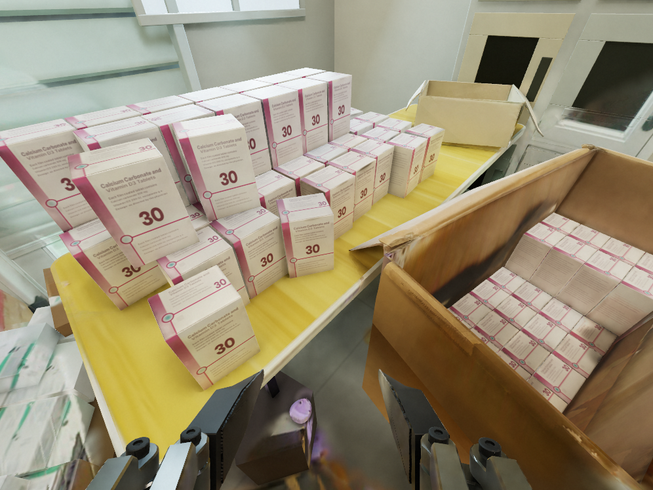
[INFO] lens-to-medicine box @ column 419, row 131 distance: 51.2 cm
[INFO] estimated 3D distance, the point at column 90, row 186 to the medicine box @ column 419, row 131: 49.6 cm
[INFO] depth of the point at column 305, row 419: 58.6 cm
[INFO] the point at column 474, row 356 or the point at column 47, row 199 farther away: The point at column 47, row 199
[INFO] range to the point at column 90, row 186: 20.5 cm
[INFO] distance from the point at column 533, row 407 to the point at column 305, row 419: 50.5 cm
[INFO] the point at column 401, row 254 or the point at column 533, row 407 nearer camera: The point at column 533, row 407
